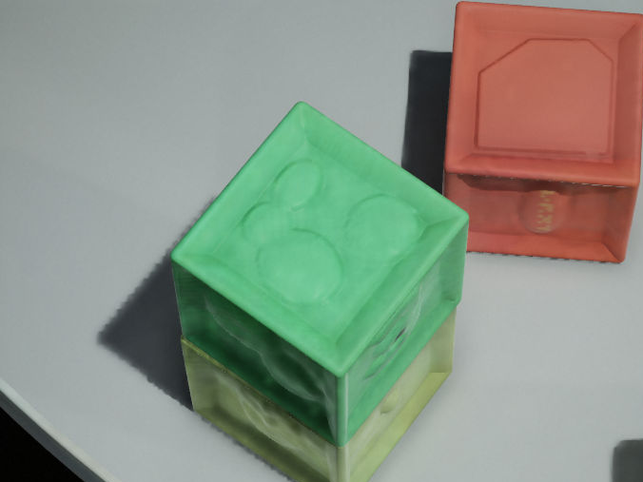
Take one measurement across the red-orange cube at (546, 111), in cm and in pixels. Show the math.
True size ≈ 7.4 cm
Endpoints: (535, 256), (554, 7)
Apparent size = √((554 - 535)² + (256 - 7)²) = 250 px
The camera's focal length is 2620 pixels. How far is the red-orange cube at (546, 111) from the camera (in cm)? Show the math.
Depth = focal length × true size / apparent size = 2620 × 7.4 / 250 = 77.6 cm
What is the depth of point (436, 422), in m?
0.74
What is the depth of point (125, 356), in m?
0.75
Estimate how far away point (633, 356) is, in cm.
74.7
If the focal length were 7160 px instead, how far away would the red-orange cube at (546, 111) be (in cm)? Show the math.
Depth = focal length × true size / apparent size = 7160 × 7.4 / 250 = 211.9 cm
